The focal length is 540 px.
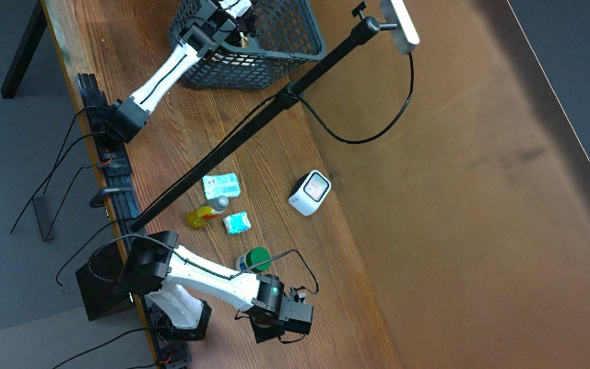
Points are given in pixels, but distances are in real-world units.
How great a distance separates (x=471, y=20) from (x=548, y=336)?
0.850m

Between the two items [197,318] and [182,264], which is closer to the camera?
[182,264]

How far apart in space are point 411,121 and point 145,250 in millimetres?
925

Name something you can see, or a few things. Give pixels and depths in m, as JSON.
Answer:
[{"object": "small white box", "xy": [314, 187], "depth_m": 1.769}, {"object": "bottle", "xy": [194, 220], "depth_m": 1.440}, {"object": "grey plastic basket", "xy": [257, 75], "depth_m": 1.682}]

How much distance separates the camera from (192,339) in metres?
1.214

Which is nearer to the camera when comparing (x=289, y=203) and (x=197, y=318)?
(x=197, y=318)

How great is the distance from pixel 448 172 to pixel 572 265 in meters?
0.401

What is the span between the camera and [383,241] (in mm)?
1756

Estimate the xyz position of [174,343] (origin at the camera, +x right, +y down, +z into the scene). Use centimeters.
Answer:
(-28.8, 38.1, 128.7)

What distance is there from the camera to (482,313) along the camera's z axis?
5.000ft

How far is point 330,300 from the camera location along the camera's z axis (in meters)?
1.679

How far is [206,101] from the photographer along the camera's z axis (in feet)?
5.544

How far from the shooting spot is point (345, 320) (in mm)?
1683

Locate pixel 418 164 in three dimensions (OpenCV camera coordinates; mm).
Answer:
(370, -60, 1613)

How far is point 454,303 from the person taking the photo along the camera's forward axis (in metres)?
1.587

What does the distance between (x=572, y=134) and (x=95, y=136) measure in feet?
3.855

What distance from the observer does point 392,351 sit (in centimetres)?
175.5

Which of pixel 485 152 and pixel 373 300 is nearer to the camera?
pixel 485 152
